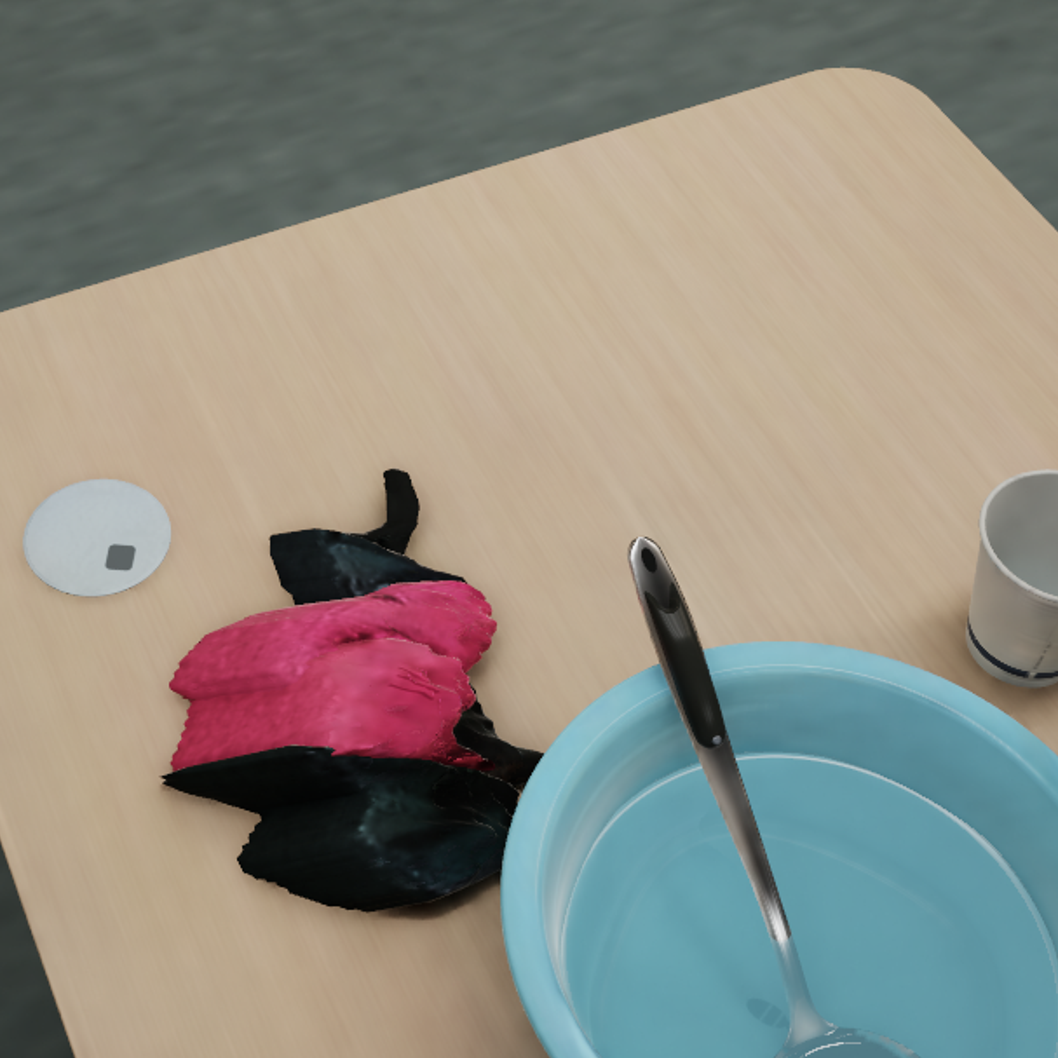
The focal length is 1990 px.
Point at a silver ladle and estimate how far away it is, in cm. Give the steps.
Pixel: (727, 792)
Endpoints: (641, 537), (775, 941)
Size in pixels = √((775 - 641)² + (941 - 537)²) = 426 px
Actual size ≈ 18.0 cm
Depth = focal length · actual size / size in pixels = 1990 · 18.0 / 426 = 84.1 cm
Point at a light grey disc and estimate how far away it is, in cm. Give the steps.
Pixel: (110, 551)
Endpoints: (23, 537), (170, 537)
Size in pixels = 170 - 23 = 147 px
Actual size ≈ 7.8 cm
Depth = focal length · actual size / size in pixels = 1990 · 7.8 / 147 = 105.6 cm
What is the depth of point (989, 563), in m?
0.929
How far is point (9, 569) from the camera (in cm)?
104.2
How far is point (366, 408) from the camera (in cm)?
110.7
